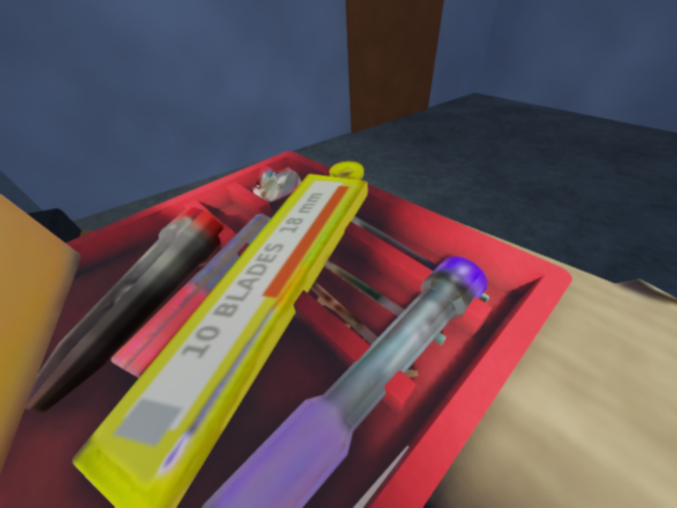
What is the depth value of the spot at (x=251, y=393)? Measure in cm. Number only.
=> 7.1
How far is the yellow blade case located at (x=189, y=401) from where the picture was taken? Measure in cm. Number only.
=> 6.2
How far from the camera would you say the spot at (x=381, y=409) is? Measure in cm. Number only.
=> 6.6
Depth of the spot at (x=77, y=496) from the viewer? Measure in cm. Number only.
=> 5.8
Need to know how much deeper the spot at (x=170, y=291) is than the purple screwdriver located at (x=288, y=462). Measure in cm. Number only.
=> 4.3
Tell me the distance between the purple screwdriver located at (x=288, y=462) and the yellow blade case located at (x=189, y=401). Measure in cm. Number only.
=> 2.9
